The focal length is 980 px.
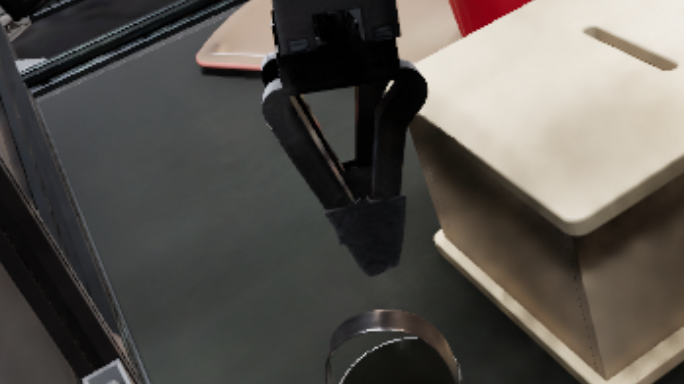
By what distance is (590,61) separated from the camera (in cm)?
42.0

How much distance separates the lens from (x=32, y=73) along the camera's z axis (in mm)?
825

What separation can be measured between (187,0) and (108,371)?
0.468 meters

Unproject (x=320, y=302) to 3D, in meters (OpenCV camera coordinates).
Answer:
(-0.010, 0.057, 0.520)

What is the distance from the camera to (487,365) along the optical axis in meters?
0.450

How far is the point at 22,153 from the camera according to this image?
716mm

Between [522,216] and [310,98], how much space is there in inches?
12.58

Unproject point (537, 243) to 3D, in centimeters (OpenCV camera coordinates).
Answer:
(8.0, 2.1, 39.7)

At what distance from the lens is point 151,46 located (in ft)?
2.783

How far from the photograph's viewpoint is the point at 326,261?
1.789 ft

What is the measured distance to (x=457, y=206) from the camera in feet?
1.534

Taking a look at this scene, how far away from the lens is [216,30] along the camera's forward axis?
2.631ft

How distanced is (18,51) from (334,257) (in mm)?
506

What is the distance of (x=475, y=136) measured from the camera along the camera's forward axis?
0.403 metres

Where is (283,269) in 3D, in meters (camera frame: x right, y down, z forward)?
(-0.031, 0.042, 0.552)
